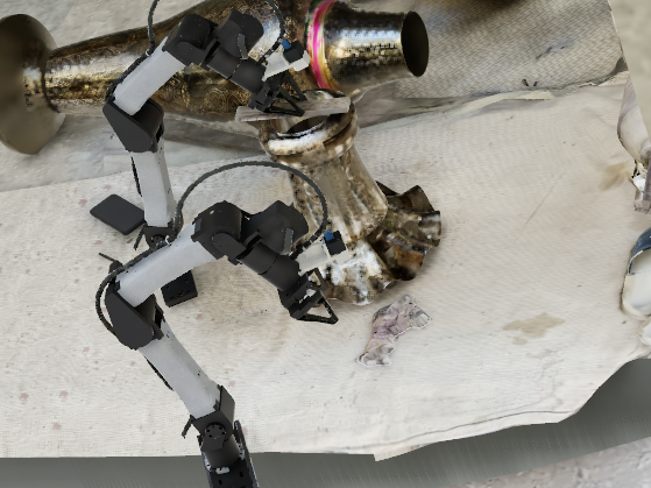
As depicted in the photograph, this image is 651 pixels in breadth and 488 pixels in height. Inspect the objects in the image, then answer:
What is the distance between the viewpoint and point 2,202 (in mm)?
5031

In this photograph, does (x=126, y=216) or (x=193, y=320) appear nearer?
(x=193, y=320)

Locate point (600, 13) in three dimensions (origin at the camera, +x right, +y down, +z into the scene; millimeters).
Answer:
(595, -499, 4909)

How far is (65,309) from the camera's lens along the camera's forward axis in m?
4.640

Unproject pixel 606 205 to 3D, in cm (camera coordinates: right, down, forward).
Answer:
(53.8, -7.4, 434.5)

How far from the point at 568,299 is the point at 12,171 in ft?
4.984

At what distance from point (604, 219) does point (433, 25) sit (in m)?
0.931

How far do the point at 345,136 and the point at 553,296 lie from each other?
49.0 cm

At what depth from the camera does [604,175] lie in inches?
173.92

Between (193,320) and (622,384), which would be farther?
(193,320)

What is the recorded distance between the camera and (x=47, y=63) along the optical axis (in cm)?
502.4

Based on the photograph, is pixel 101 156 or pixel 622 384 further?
pixel 101 156

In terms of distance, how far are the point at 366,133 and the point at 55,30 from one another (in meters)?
1.153

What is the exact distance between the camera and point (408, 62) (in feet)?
15.620

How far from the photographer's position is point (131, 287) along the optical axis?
380.7 centimetres

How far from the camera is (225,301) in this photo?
4.493 m

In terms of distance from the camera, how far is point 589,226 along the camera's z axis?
4314 millimetres
